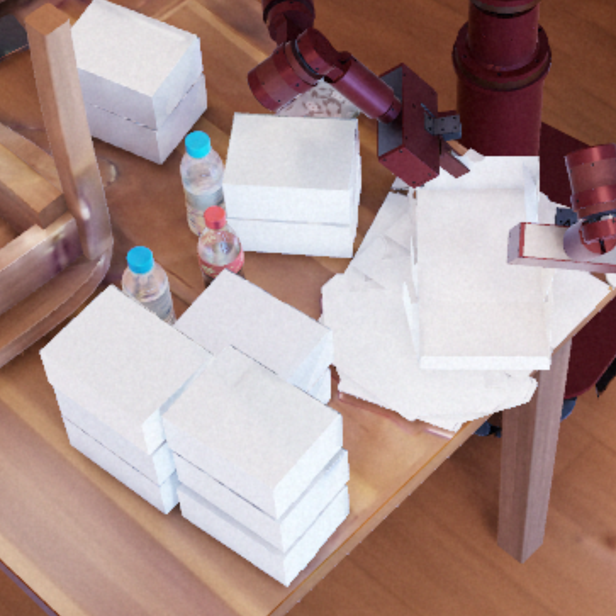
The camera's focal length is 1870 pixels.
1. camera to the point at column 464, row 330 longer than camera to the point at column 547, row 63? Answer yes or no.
no
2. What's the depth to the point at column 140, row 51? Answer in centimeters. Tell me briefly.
The point at column 140, row 51 sits about 250 centimeters away.
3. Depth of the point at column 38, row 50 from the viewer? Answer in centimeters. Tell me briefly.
Its depth is about 213 centimeters.
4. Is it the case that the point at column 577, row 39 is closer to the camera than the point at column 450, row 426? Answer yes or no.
no
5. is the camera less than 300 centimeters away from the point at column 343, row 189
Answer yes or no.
yes
